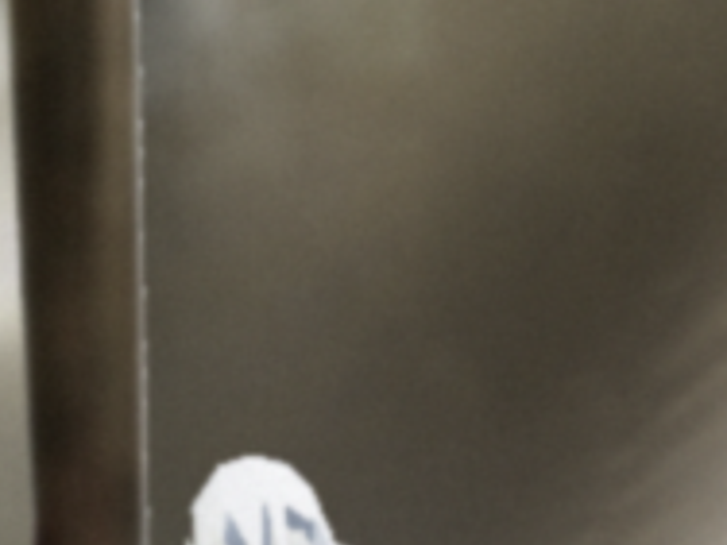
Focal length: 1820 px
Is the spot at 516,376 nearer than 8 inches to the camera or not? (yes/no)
yes
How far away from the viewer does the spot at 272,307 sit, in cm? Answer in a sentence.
Looking through the camera, the spot at 272,307 is about 13.1 centimeters away.
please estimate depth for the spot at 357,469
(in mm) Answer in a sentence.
In this image, the depth of the spot at 357,469 is roughly 151 millimeters.
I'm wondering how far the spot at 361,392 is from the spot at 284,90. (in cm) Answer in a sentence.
The actual distance between the spot at 284,90 and the spot at 361,392 is close to 3.5 centimeters.
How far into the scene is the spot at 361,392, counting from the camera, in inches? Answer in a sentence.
Looking through the camera, the spot at 361,392 is about 5.6 inches away.
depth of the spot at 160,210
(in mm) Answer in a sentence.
The distance from the camera to the spot at 160,210 is 121 millimeters.
